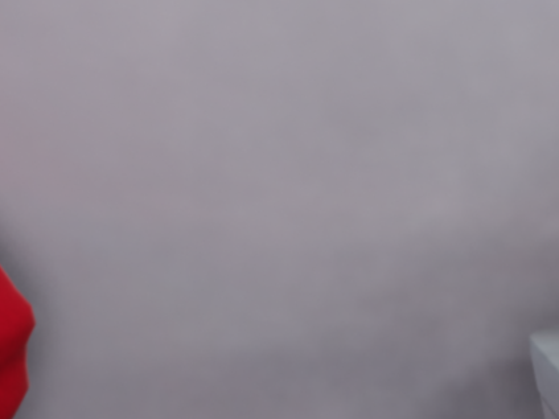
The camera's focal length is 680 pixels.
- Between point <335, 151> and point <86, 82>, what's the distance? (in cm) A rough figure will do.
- Best guess: 5 centimeters.
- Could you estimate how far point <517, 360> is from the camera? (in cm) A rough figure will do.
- About 17 centimeters.
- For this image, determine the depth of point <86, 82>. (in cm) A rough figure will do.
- 13 centimeters from the camera.
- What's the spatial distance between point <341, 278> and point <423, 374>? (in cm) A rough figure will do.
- Estimated: 3 centimeters.
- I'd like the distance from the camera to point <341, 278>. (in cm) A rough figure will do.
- Around 16 centimeters.
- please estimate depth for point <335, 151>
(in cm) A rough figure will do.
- Approximately 15 centimeters.
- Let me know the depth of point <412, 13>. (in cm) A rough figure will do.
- About 16 centimeters from the camera.
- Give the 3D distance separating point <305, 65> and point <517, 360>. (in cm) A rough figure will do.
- The distance is about 9 centimeters.
